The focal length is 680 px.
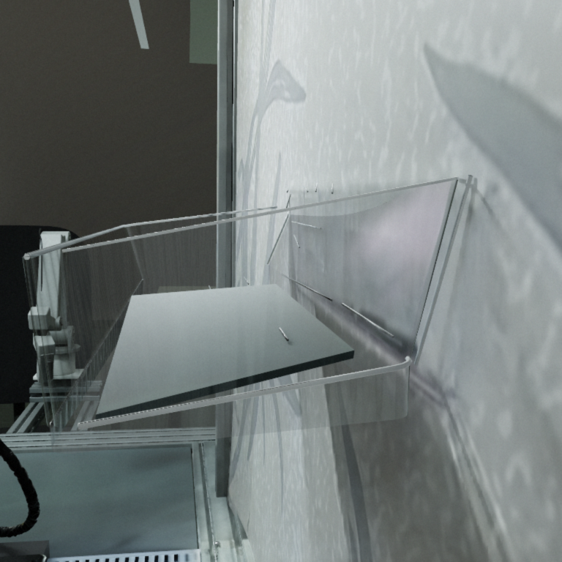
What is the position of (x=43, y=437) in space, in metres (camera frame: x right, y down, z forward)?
(-0.413, 0.273, 1.178)

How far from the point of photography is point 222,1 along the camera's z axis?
873 mm

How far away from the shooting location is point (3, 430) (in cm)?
210.6

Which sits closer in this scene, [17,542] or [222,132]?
[17,542]

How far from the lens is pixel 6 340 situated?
211.6 centimetres

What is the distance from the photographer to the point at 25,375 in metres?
2.124

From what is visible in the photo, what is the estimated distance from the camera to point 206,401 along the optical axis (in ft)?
0.682

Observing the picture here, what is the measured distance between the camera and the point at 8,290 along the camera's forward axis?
2127 millimetres

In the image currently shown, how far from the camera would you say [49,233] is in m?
1.377

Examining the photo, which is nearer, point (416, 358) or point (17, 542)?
point (416, 358)

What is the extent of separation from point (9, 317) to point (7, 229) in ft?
0.916

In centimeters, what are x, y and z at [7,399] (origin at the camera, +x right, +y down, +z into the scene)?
(-84.9, 36.7, 210.5)

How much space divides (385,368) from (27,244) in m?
2.103

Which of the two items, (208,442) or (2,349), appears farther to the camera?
(2,349)

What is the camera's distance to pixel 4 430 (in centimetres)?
210.6

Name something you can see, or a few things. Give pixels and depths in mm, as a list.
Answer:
- clear plastic bin [105,334]: 197 mm

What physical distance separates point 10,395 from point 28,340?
0.580ft

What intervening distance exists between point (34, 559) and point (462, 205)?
0.654 m
